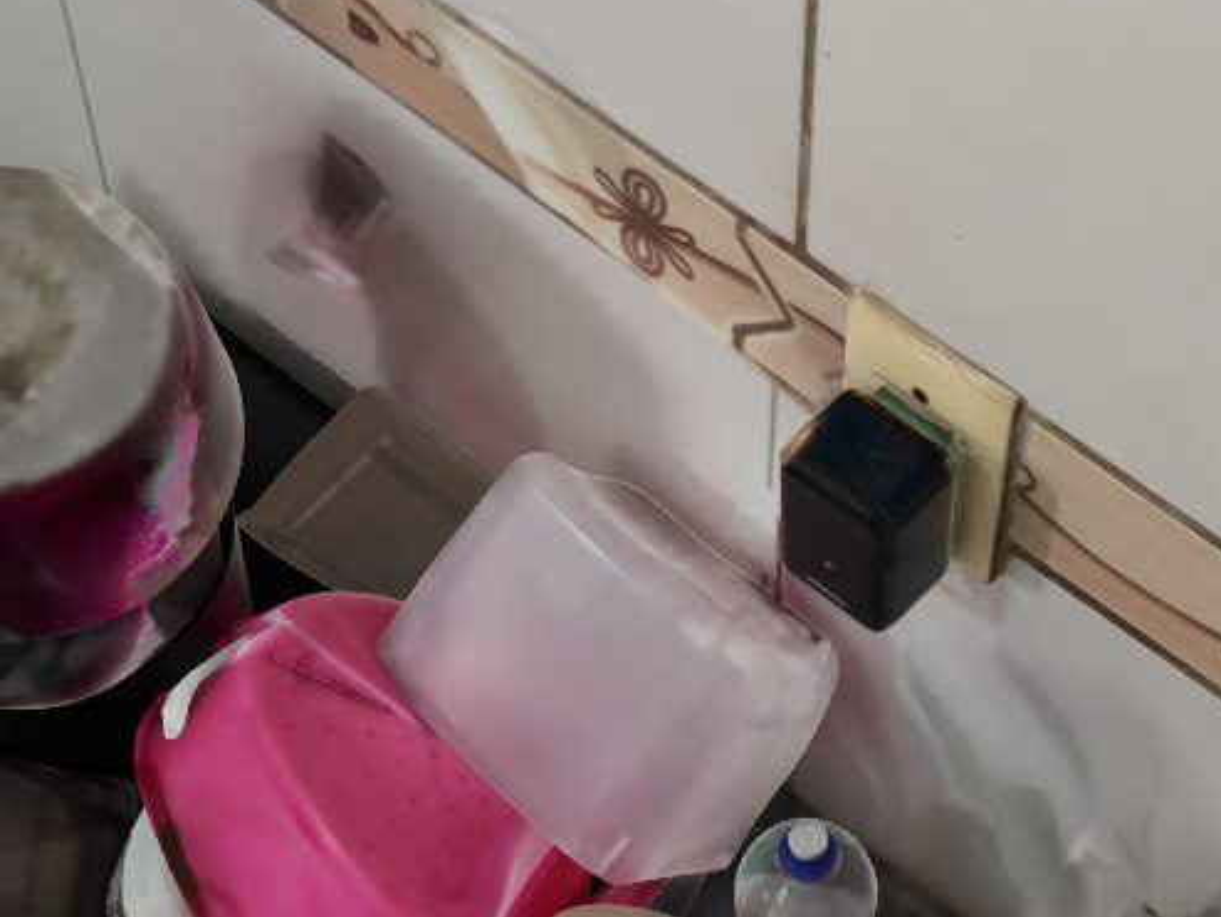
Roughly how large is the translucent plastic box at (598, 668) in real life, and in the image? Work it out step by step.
Real span ≈ 17.4 cm
Opposite edges: (445, 548), (768, 801)
Span in pixels = √((768 - 445)² + (801 - 548)²) = 410 px
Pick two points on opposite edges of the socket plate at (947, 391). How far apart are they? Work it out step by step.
Real span ≈ 10.1 cm
Opposite edges: (869, 294), (1010, 517)
Span in pixels = √((1010 - 869)² + (517 - 294)²) = 264 px
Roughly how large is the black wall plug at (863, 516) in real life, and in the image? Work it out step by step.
Real span ≈ 8.9 cm
Opposite edges: (854, 619), (875, 388)
Span in pixels = √((875 - 854)² + (619 - 388)²) = 232 px
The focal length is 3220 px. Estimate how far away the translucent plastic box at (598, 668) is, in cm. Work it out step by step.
Distance from the camera = focal length · real span / span in pixels = 3220 · 17.4 / 410 = 136.7 cm
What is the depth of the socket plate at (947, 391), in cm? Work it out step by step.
Distance from the camera = focal length · real span / span in pixels = 3220 · 10.1 / 264 = 123.2 cm
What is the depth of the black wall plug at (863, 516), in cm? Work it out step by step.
Distance from the camera = focal length · real span / span in pixels = 3220 · 8.9 / 232 = 123.5 cm
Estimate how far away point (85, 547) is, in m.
1.262
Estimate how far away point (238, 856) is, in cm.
130.1
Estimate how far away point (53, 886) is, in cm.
137.3
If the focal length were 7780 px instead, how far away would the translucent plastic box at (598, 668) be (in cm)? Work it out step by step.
Distance from the camera = focal length · real span / span in pixels = 7780 · 17.4 / 410 = 330.2 cm
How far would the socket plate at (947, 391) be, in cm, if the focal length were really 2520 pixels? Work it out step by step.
Distance from the camera = focal length · real span / span in pixels = 2520 · 10.1 / 264 = 96.4 cm
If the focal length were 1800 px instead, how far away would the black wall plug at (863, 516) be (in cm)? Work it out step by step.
Distance from the camera = focal length · real span / span in pixels = 1800 · 8.9 / 232 = 69.1 cm
